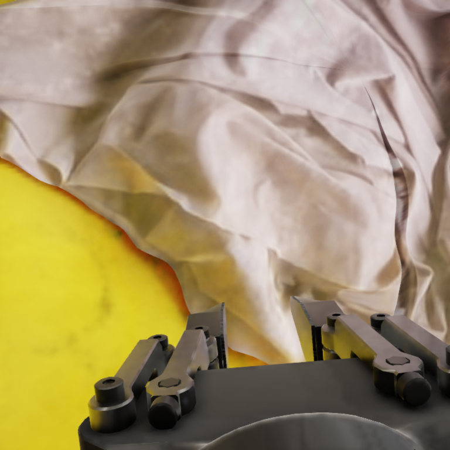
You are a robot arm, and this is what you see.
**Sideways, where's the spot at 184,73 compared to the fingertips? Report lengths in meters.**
0.033m left

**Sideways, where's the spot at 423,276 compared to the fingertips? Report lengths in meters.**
0.098m right

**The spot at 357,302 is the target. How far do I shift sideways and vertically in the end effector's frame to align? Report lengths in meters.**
0.057m right, 0.013m down

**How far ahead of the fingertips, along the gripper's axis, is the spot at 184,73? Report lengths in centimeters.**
3.9cm

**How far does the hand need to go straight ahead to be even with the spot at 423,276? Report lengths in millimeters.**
67mm

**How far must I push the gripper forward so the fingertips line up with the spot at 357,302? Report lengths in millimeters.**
49mm

